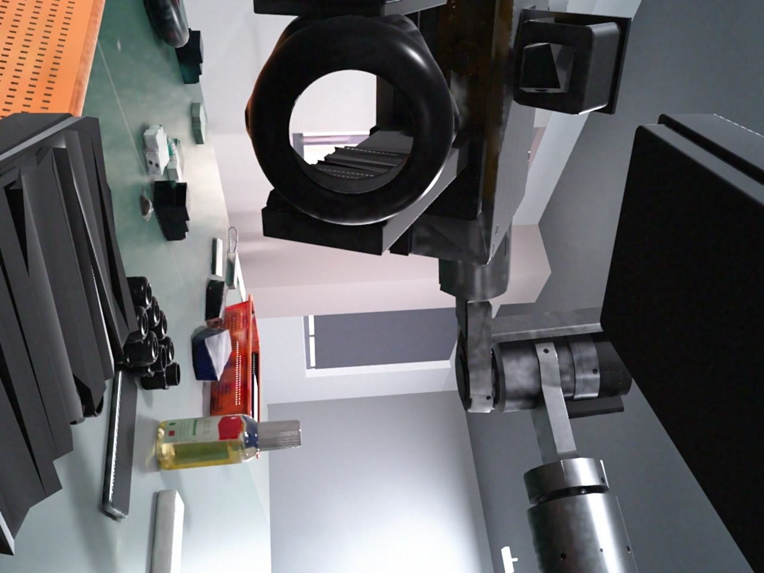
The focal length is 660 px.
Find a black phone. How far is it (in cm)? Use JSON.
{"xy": [126, 391], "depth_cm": 77.0}
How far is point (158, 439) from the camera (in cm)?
94.1
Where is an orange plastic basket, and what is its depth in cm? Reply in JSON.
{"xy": [67, 86], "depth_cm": 39.9}
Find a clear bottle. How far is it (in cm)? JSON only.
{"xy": [225, 446], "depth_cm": 94.7}
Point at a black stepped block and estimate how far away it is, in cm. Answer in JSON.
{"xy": [193, 50], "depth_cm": 128.0}
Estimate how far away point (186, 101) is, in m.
1.38
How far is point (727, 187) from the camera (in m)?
0.06
